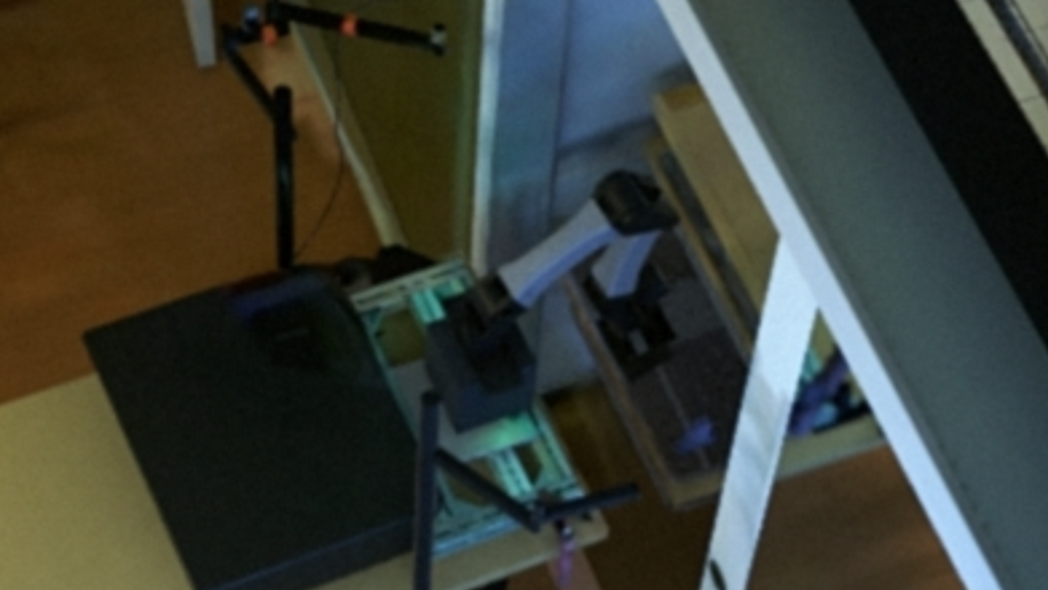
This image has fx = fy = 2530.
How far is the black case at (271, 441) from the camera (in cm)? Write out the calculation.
True size ~ 54.5 cm
Opposite edges: (204, 289), (333, 581)
Apparent size = sqrt((333 - 204)**2 + (581 - 289)**2) = 319 px
Distance from the camera = focal length * true size / apparent size = 2530 * 54.5 / 319 = 432.2 cm
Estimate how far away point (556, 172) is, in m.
4.539
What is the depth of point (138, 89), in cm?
563.6
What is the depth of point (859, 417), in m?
3.234
